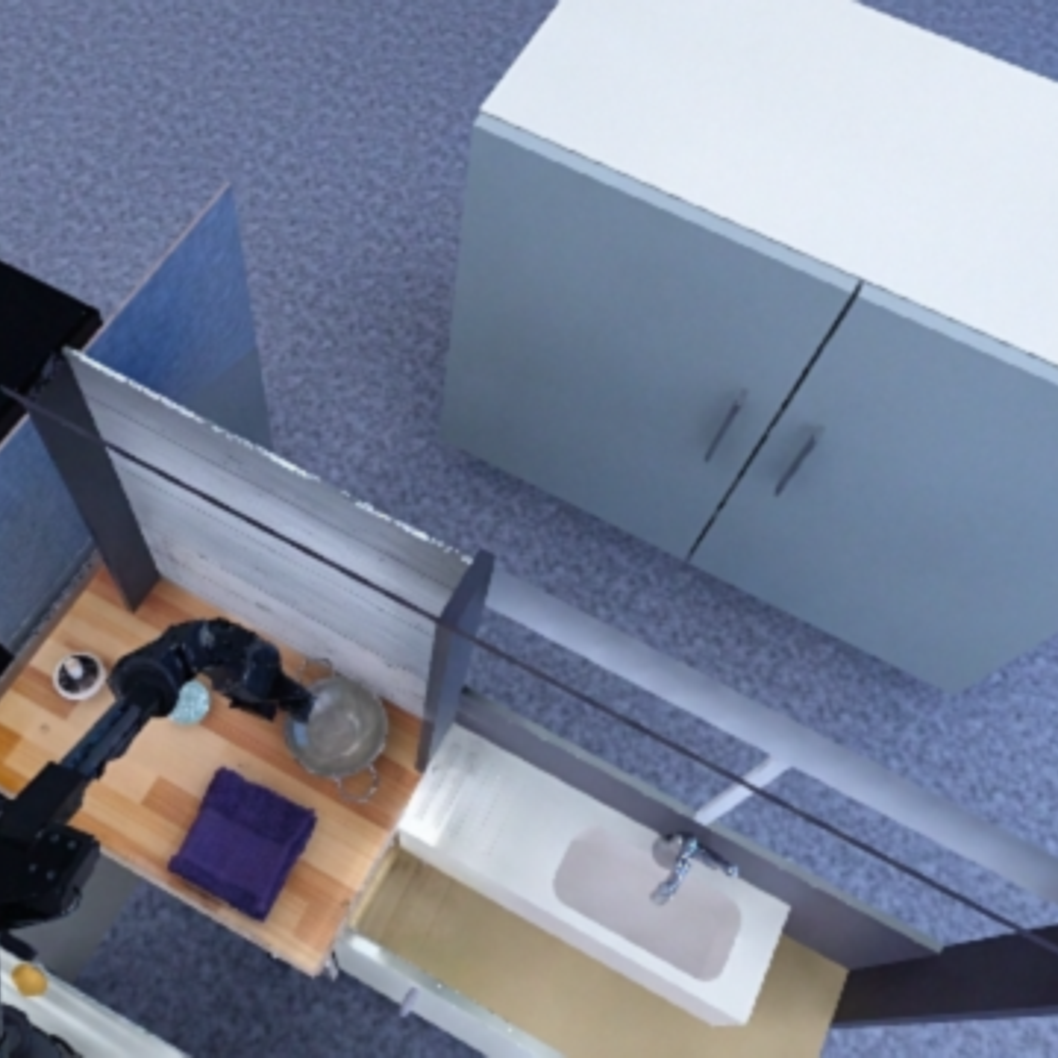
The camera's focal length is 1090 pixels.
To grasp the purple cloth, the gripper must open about 3.9 inches.
